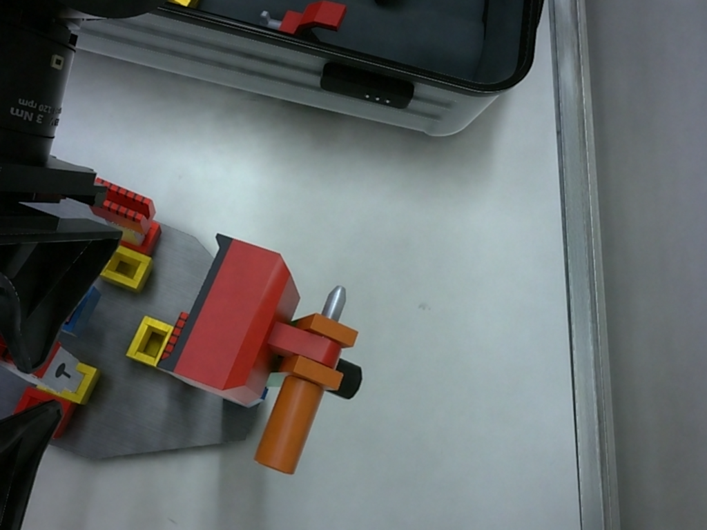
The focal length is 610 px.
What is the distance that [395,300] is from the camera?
1.883 ft

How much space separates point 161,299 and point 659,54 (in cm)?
52.8

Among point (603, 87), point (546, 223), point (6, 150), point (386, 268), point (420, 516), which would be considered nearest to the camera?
point (6, 150)

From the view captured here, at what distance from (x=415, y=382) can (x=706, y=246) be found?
0.28 meters

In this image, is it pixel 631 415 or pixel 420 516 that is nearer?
pixel 420 516

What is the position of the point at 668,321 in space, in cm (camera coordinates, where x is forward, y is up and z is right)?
(55.5, -5.2, 28.5)

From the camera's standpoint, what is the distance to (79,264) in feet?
0.96

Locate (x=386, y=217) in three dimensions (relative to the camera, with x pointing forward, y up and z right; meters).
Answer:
(0.593, 0.046, 0.032)

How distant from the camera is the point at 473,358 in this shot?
0.58 meters

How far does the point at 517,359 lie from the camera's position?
23.03 inches

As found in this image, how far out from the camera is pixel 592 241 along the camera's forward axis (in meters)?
0.66

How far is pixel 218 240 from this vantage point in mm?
249

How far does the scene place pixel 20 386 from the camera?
1.562ft

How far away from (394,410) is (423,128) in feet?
0.88

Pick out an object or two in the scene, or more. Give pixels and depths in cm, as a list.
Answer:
- orange cylindrical handle (302,399): 24.2 cm

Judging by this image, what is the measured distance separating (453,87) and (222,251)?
0.32 meters

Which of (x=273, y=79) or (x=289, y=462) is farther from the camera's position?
(x=273, y=79)

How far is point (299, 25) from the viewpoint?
0.55 metres
